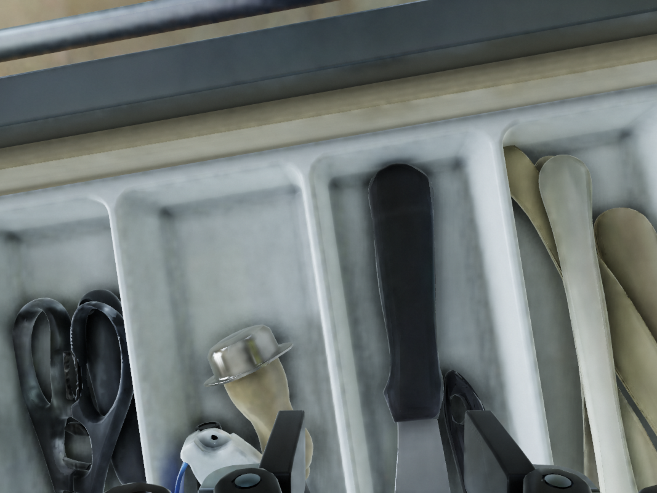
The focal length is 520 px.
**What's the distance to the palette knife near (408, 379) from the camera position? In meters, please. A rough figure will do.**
0.26 metres

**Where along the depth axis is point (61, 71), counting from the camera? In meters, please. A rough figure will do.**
0.20 metres

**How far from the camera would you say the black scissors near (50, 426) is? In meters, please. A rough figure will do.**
0.29 metres

